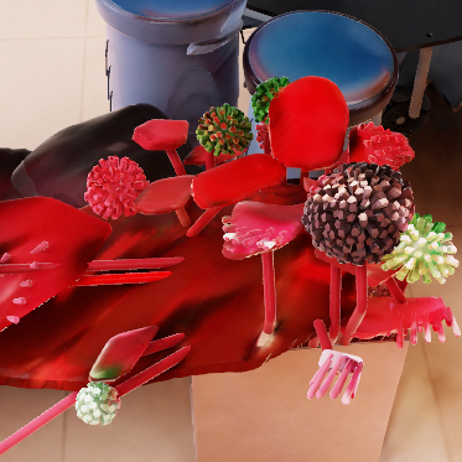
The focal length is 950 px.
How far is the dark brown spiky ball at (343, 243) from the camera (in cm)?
107.0
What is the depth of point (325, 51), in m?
1.52
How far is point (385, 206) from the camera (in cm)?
102.2
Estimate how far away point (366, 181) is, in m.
1.02
